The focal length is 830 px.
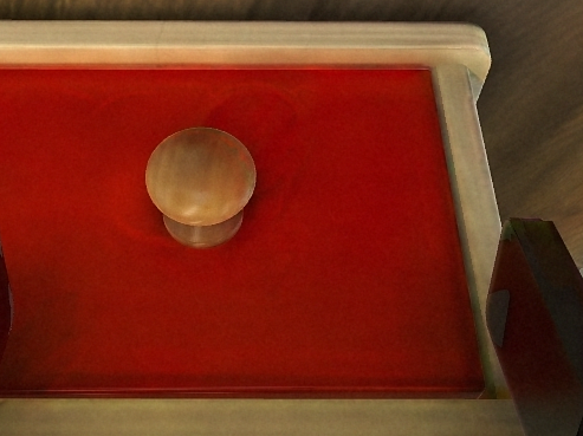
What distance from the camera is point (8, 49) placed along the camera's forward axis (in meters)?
0.201

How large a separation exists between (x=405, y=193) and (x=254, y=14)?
2.45 inches

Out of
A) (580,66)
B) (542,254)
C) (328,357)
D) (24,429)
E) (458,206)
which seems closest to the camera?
(542,254)

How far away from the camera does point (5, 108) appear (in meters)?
0.200

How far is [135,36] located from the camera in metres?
0.204

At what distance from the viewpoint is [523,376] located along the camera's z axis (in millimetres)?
123

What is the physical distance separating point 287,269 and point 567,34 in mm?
106

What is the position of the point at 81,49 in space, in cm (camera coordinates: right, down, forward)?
(-5.2, -4.2, 20.2)

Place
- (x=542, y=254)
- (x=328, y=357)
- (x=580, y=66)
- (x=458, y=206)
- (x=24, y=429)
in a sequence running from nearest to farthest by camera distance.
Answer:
(x=542, y=254)
(x=24, y=429)
(x=328, y=357)
(x=458, y=206)
(x=580, y=66)

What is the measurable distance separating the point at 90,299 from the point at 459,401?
0.078 meters

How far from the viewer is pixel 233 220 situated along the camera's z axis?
182mm

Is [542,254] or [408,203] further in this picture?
[408,203]

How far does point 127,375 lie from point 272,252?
1.62 inches

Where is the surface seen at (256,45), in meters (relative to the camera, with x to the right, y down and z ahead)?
(-0.009, -0.043, 0.205)

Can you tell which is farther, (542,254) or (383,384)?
(383,384)

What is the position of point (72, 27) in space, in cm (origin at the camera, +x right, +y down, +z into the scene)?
(-5.5, -4.8, 20.4)

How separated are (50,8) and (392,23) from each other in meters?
0.087

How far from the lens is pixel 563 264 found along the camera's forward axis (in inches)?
4.72

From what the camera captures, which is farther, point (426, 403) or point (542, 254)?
point (426, 403)

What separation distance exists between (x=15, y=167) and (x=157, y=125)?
3.5 cm

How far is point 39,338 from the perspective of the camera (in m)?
0.169

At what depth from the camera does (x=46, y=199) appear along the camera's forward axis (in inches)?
7.36

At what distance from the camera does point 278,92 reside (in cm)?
20.8
